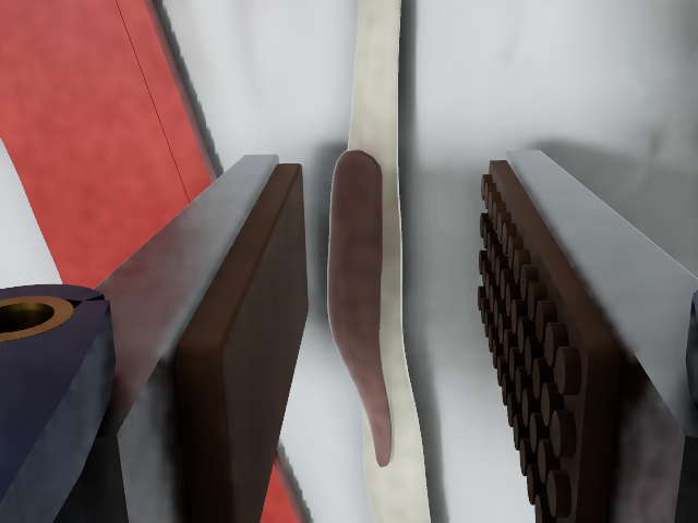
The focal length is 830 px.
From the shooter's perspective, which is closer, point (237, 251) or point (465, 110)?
point (237, 251)

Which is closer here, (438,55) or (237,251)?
(237,251)

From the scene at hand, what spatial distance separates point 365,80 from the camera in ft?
0.369

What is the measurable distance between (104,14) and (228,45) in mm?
17

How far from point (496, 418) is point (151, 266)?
86mm

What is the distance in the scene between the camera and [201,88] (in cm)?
12.1

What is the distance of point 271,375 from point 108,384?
31 mm

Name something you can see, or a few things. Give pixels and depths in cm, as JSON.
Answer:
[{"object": "long cream utensil", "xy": [378, 338], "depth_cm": 11.9}]

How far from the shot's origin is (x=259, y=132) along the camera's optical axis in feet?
0.403

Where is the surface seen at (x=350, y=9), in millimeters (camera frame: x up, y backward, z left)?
(36, -116, 0)

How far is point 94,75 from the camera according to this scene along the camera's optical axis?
0.116 meters

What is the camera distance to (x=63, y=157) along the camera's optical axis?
121 millimetres

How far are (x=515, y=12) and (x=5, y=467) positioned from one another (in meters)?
0.101

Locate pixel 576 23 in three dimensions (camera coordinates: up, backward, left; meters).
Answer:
(0.033, -0.115, -0.032)

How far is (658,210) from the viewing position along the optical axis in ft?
0.406

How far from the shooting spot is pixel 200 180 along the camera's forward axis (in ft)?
0.397

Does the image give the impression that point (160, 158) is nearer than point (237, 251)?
No

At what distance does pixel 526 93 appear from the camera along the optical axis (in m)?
0.119
